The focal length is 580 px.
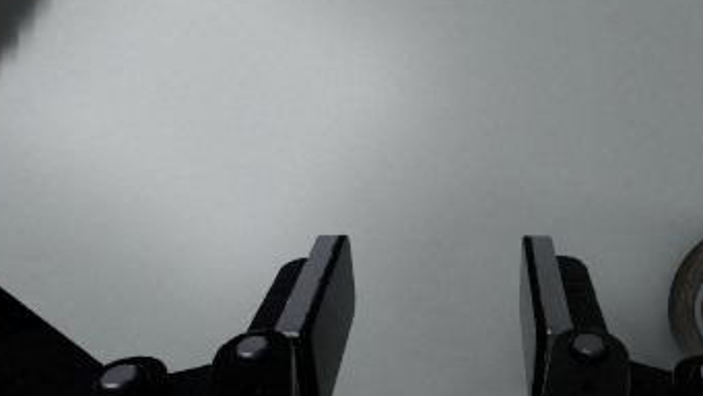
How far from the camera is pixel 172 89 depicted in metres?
0.312

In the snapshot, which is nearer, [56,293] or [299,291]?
[299,291]

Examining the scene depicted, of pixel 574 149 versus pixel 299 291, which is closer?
pixel 299 291

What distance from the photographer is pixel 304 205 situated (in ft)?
0.977

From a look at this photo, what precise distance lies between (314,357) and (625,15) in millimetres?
247

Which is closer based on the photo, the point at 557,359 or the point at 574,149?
the point at 557,359

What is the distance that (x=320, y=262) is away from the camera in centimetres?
12.3

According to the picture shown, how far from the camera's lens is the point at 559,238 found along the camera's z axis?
27.2 centimetres

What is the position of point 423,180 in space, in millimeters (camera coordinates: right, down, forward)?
(37, -9, 286)

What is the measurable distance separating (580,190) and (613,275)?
45 mm

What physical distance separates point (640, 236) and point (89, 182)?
0.904 ft

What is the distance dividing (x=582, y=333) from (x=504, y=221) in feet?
0.624

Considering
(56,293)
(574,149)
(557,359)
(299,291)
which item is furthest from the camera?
(56,293)

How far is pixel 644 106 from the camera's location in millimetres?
264

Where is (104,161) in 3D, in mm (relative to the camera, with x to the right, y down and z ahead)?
(-118, -17, 318)

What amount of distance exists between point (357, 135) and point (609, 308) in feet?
0.500

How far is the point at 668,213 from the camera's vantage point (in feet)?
0.855

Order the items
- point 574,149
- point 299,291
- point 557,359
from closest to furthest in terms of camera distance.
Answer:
point 557,359 → point 299,291 → point 574,149

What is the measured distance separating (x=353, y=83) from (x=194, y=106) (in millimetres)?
80

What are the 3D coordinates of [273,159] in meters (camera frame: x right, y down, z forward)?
(-0.036, -0.019, 0.301)

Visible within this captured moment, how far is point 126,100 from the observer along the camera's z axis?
317mm

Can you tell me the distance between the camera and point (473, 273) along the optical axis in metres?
0.280

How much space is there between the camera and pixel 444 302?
283 millimetres
